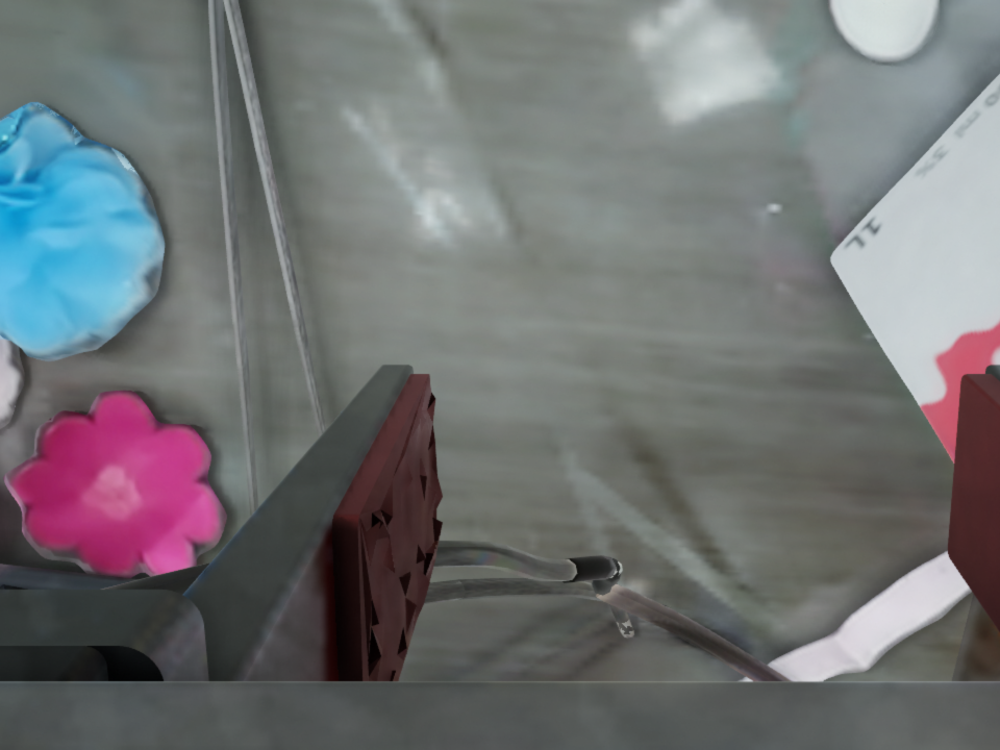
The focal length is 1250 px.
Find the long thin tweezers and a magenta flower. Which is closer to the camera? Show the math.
Long thin tweezers: at (223, 124), depth ~ 24.5 cm
Magenta flower: at (82, 467), depth ~ 28.2 cm
Comparison: 24.5 < 28.2
Answer: long thin tweezers
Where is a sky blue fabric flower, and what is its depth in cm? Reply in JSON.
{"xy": [92, 236], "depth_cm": 25.4}
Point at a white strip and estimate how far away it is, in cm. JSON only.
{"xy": [888, 621], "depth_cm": 29.7}
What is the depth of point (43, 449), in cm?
28.1
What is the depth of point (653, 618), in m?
0.278
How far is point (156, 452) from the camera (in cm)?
28.1
